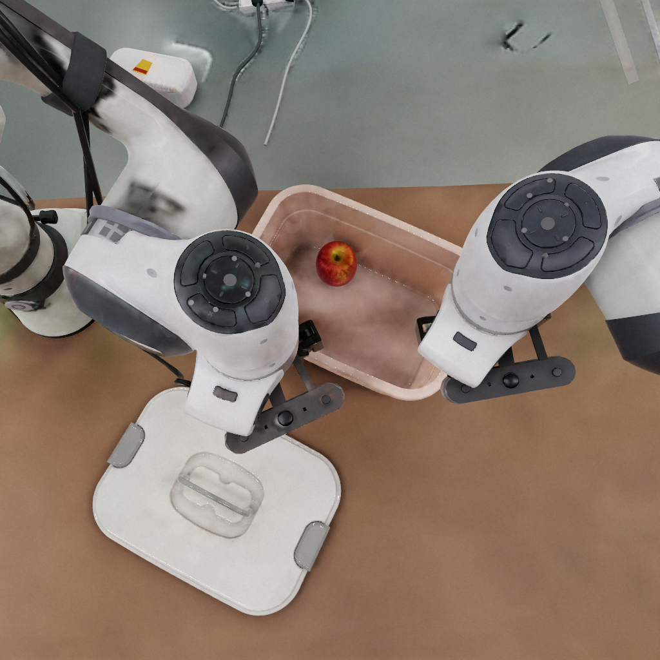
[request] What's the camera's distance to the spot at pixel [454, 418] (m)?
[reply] 0.84
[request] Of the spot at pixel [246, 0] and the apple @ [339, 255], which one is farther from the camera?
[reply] spot at pixel [246, 0]
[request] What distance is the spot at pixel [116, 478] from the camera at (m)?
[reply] 0.78
